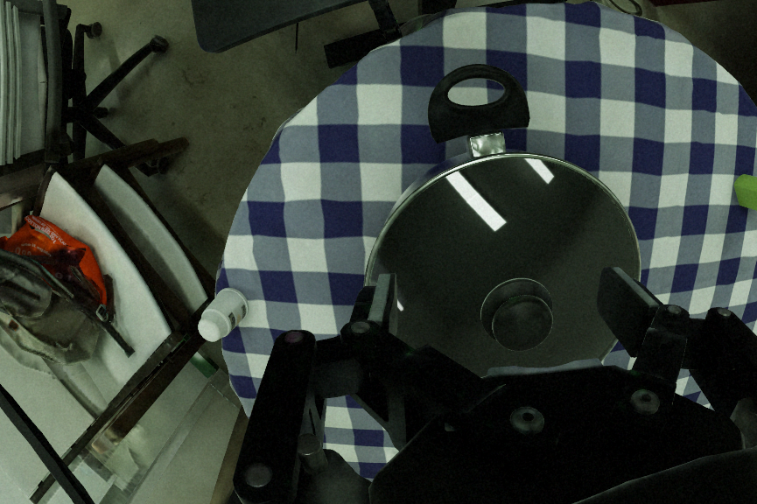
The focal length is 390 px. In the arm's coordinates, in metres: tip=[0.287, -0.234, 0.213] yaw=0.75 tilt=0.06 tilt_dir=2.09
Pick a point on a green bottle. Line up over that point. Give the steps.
Green bottle: at (746, 187)
Where the gripper would land: (465, 209)
Offset right in the picture ≈ 0.383 m
Offset up in the picture ≈ 0.000 m
Picture right, in the arm's axes = (cos(yaw), sin(yaw)) = (cos(0.75), sin(0.75)) = (0.732, 0.682)
Picture up, in the arm's axes = (-sin(yaw), cos(yaw)) = (-0.682, 0.732)
Move = offset right × picture right + offset up × picture up = 0.383 × (0.732, 0.682) + 0.000 × (-0.682, 0.732) = (0.280, 0.261) m
Goal = tip + move = (0.287, -0.234) + (0.280, 0.261) = (0.567, 0.027) m
Length of the move = √(0.280² + 0.261²) = 0.383 m
Lined up before moving (within 0.02 m)? 0.383 ≥ 0.02, so no
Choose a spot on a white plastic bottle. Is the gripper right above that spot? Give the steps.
White plastic bottle: at (222, 317)
Where the gripper would land: (465, 209)
Offset right in the picture ≈ -0.254 m
Offset up in the picture ≈ -0.136 m
Picture right, in the arm's axes = (cos(yaw), sin(yaw)) = (cos(0.75), sin(0.75)) = (0.732, 0.682)
Picture up, in the arm's axes = (-sin(yaw), cos(yaw)) = (-0.682, 0.732)
Move = offset right × picture right + offset up × picture up = -0.254 × (0.732, 0.682) + (-0.136) × (-0.682, 0.732) = (-0.093, -0.273) m
Goal = tip + move = (0.287, -0.234) + (-0.093, -0.273) = (0.194, -0.507) m
Length of the move = √((-0.093)² + (-0.273)²) = 0.288 m
Lined up (within 0.02 m)? 0.288 ≥ 0.02, so no
